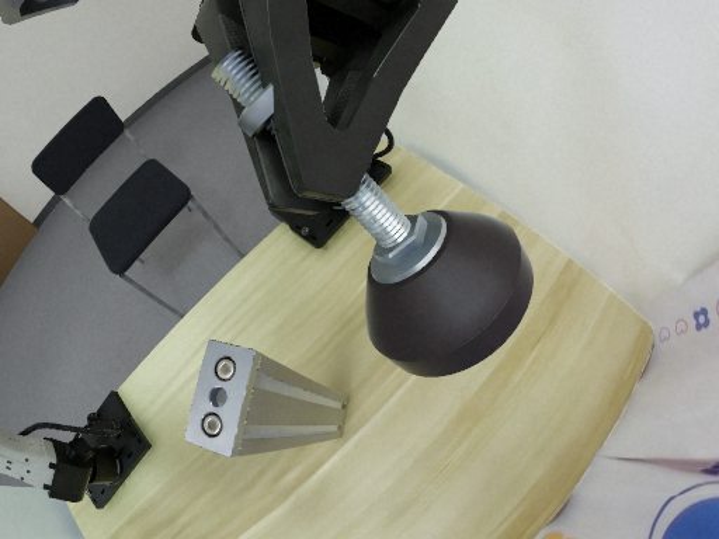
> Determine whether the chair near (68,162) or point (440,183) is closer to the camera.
point (440,183)
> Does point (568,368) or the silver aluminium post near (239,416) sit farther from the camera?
point (568,368)
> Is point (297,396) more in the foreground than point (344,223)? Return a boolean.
true
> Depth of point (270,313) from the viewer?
50.2 centimeters
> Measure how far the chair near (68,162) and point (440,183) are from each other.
132.7 centimeters
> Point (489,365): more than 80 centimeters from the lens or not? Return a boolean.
false
